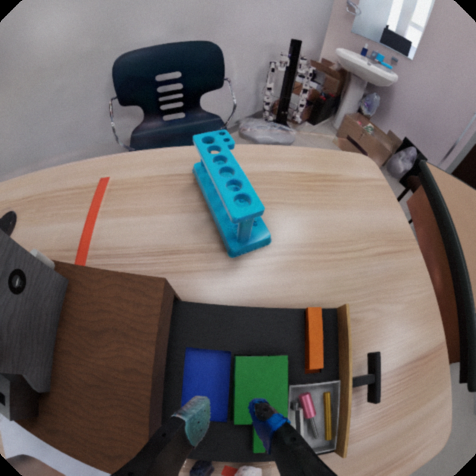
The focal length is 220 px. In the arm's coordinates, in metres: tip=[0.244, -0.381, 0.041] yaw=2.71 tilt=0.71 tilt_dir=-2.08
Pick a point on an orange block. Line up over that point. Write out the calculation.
Orange block: pixel (314, 317)
Spot straight below the gripper: (227, 376)
Offset right in the picture ≈ 0.089 m
Offset up in the picture ≈ 0.058 m
Picture right, in the arm's axes = (cos(yaw), sin(yaw)) = (cos(2.71), sin(2.71)) = (-0.908, 0.418)
Picture up, in the arm's axes = (-sin(yaw), cos(yaw)) = (-0.418, -0.908)
Move = offset right × picture right + offset up × picture up = 0.089 × (-0.908, 0.418) + 0.058 × (-0.418, -0.908) = (-0.105, -0.015) m
Goal = tip + move = (0.244, -0.381) + (-0.105, -0.015) = (0.139, -0.396) m
Distance to move = √((-0.105)² + (-0.015)²) = 0.106 m
Lined up to begin with (within 0.02 m)? 0.106 ≥ 0.02, so no
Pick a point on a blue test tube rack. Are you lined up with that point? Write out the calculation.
Blue test tube rack: pixel (230, 195)
Spot straight below the gripper: (227, 376)
Offset right in the picture ≈ -0.001 m
Offset up in the picture ≈ 0.174 m
Picture right, in the arm's axes = (cos(yaw), sin(yaw)) = (cos(2.71), sin(2.71)) = (-0.908, 0.418)
Picture up, in the arm's axes = (-sin(yaw), cos(yaw)) = (-0.418, -0.908)
Move = offset right × picture right + offset up × picture up = -0.001 × (-0.908, 0.418) + 0.174 × (-0.418, -0.908) = (-0.072, -0.158) m
Goal = tip + move = (0.244, -0.381) + (-0.072, -0.158) = (0.172, -0.539) m
Distance to move = √((-0.072)² + (-0.158)²) = 0.174 m
Lined up (within 0.02 m)? 0.174 ≥ 0.02, so no
